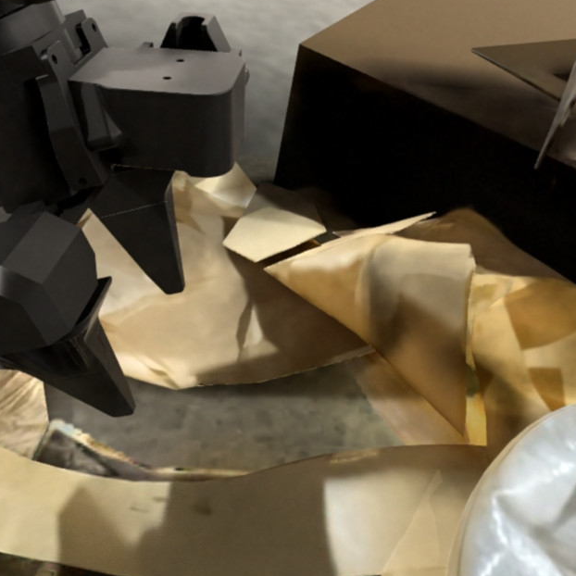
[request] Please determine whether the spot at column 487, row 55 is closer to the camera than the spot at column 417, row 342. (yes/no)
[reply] no
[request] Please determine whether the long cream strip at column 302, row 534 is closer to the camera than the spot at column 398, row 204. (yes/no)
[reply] yes
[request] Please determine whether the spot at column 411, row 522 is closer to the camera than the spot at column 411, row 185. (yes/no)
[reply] yes
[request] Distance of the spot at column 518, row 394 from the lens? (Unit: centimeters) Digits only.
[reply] 39.7
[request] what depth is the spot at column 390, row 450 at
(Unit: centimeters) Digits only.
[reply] 41.7
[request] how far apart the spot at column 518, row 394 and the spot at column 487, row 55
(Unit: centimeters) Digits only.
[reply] 27.5
